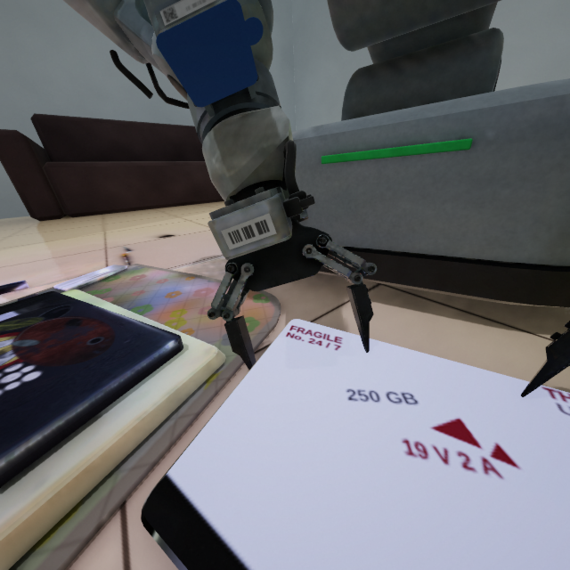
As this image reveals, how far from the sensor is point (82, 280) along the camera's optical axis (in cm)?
47.0

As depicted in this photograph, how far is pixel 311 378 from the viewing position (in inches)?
6.79

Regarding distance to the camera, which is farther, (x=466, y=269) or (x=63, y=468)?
(x=466, y=269)

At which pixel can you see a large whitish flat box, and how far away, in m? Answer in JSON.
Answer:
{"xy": [44, 477], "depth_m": 0.134}

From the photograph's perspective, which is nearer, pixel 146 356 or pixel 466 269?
pixel 146 356

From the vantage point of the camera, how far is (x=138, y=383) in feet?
0.641

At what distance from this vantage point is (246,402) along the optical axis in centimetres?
15.8

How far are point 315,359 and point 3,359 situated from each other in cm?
29.5

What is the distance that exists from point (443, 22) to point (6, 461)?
0.600m

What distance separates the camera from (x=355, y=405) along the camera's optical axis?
0.150 meters

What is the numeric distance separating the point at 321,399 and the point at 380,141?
285 millimetres

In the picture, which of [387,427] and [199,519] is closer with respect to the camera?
[199,519]

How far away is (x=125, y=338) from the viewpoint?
0.229 m

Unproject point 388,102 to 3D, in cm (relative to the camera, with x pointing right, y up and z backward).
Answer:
(15.2, 26.8, -31.9)

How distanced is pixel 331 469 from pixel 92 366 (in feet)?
0.700

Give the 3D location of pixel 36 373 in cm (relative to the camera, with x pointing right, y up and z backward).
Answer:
(-21.5, -7.7, -18.9)

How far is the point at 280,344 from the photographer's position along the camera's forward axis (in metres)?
0.210

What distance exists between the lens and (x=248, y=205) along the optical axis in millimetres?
113
